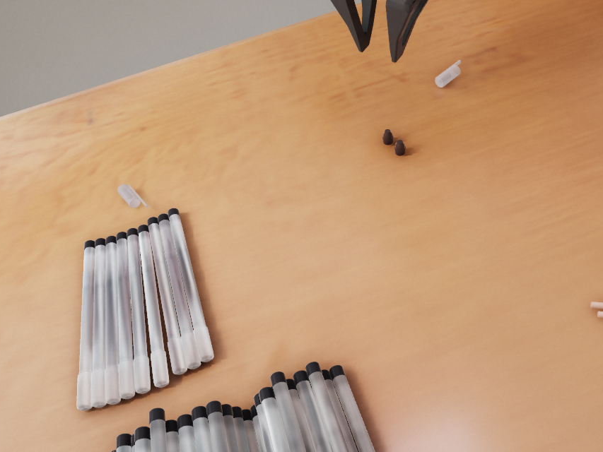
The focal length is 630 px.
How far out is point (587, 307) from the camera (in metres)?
0.416

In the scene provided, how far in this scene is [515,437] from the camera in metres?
0.371

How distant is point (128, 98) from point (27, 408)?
330 mm

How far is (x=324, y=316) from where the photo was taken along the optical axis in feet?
1.461

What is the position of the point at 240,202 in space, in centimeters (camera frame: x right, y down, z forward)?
(-5.1, -2.0, 52.9)

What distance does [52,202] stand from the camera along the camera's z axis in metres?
0.567

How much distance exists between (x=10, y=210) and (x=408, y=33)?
1.239ft

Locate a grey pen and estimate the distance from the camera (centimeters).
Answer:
[188,443], 36.9 centimeters

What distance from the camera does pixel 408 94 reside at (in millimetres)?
582

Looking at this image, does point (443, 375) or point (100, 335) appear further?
point (100, 335)

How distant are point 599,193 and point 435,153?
13.1 centimetres

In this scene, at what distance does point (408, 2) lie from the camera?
0.456 metres

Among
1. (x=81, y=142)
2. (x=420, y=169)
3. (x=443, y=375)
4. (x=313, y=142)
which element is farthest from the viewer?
(x=81, y=142)

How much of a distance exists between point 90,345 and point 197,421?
0.120m

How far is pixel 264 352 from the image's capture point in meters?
0.435

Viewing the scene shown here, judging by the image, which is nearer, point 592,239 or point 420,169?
point 592,239

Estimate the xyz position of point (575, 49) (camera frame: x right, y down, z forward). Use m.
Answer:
(0.255, -0.164, 0.584)

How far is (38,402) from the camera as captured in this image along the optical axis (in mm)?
440

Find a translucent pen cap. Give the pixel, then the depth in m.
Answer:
[445,80], 0.574 m
